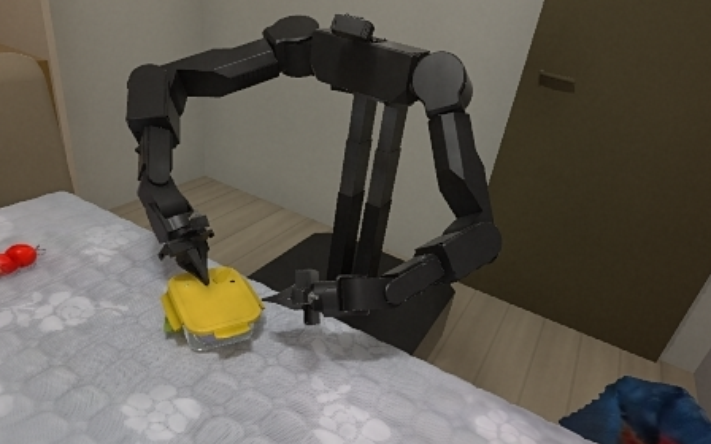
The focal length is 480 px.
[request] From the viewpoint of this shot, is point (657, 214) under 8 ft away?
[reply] yes
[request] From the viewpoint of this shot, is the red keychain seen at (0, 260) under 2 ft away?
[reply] no
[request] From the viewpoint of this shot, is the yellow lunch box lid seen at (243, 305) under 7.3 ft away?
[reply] yes
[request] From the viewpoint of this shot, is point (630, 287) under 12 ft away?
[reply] yes
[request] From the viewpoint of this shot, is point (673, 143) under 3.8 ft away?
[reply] no
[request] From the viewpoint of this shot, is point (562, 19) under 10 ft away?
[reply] yes
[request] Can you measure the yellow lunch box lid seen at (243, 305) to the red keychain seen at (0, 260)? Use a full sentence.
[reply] Between the yellow lunch box lid seen at (243, 305) and the red keychain seen at (0, 260), the distance is 1.7 ft.
